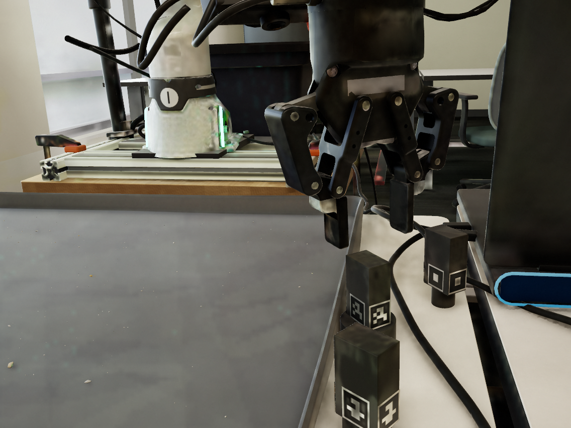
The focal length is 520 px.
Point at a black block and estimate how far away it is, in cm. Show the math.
Location: (376, 387)
Edges: (334, 375), (399, 375)
Size in pixels = 399 - 334 = 65 px
Actual size ≈ 3.5 cm
Distance = focal length · actual size / size in pixels = 520 · 3.5 / 65 = 28.0 cm
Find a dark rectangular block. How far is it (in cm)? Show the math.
Location: (445, 282)
Edges: (444, 308), (446, 225)
Size in pixels = √((446 - 444)² + (308 - 225)²) = 83 px
Actual size ≈ 7.0 cm
Distance = focal length · actual size / size in pixels = 520 · 7.0 / 83 = 43.9 cm
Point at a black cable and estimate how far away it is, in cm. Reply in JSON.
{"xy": [438, 364], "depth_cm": 34.7}
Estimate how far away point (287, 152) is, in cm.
32.2
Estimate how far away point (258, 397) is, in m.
0.33
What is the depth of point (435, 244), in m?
0.43
